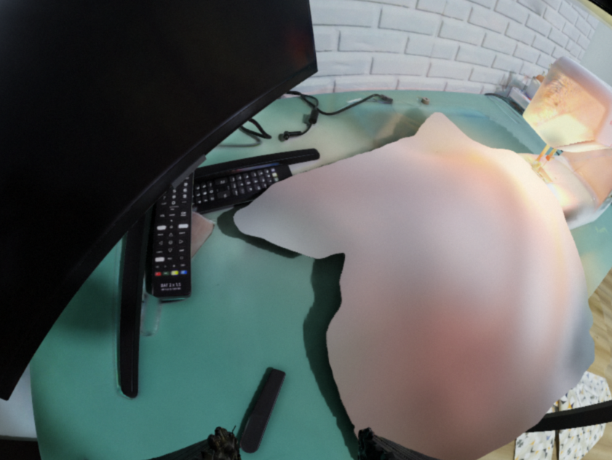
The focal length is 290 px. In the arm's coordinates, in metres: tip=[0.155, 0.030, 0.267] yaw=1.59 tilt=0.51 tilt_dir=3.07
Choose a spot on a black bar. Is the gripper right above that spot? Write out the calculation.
Black bar: at (272, 386)
Going straight down, the gripper lands at: (288, 420)
Offset right in the image: about -0.015 m
Offset up in the image: about 0.034 m
Image right, in the arm's axes = (cos(yaw), sin(yaw)) = (cos(1.59), sin(1.59)) = (-0.019, 1.000)
Image up, in the arm's axes = (-sin(yaw), cos(yaw)) = (-1.000, -0.019)
Move = offset right * image right + offset up * image up = -0.015 * (-0.019, 1.000) + 0.034 * (-1.000, -0.019) = (-0.034, -0.016) m
Target = tip + move = (0.155, 0.030) + (-0.034, -0.016) = (0.121, 0.014) m
Distance to move = sqrt((-0.034)^2 + (-0.016)^2) = 0.038 m
Lined up (within 0.02 m)? 0.038 >= 0.02, so no
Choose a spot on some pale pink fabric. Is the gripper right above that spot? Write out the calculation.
Pale pink fabric: at (476, 270)
Going straight down, the gripper lands at: (288, 420)
Offset right in the image: about 0.209 m
Offset up in the image: about 0.143 m
Image right, in the arm's axes = (cos(yaw), sin(yaw)) = (cos(1.59), sin(1.59)) = (-0.019, 1.000)
Image up, in the arm's axes = (-sin(yaw), cos(yaw)) = (-1.000, -0.019)
Move = offset right * image right + offset up * image up = 0.209 * (-0.019, 1.000) + 0.143 * (-1.000, -0.019) = (-0.147, 0.206) m
Target = tip + move = (0.155, 0.030) + (-0.147, 0.206) = (0.008, 0.236) m
Distance to move = sqrt((-0.147)^2 + 0.206^2) = 0.253 m
Lined up (within 0.02 m)? 0.253 >= 0.02, so no
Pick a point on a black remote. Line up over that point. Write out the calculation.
Black remote: at (170, 216)
Going straight down, the gripper lands at: (288, 420)
Offset right in the image: about -0.143 m
Offset up in the image: about 0.210 m
Image right, in the arm's axes = (cos(yaw), sin(yaw)) = (cos(1.59), sin(1.59)) = (-0.019, 1.000)
Image up, in the arm's axes = (-sin(yaw), cos(yaw)) = (-1.000, -0.019)
Move = offset right * image right + offset up * image up = -0.143 * (-0.019, 1.000) + 0.210 * (-1.000, -0.019) = (-0.207, -0.147) m
Target = tip + move = (0.155, 0.030) + (-0.207, -0.147) = (-0.052, -0.117) m
Distance to move = sqrt((-0.207)^2 + (-0.147)^2) = 0.254 m
Lined up to begin with (within 0.02 m)? 0.254 >= 0.02, so no
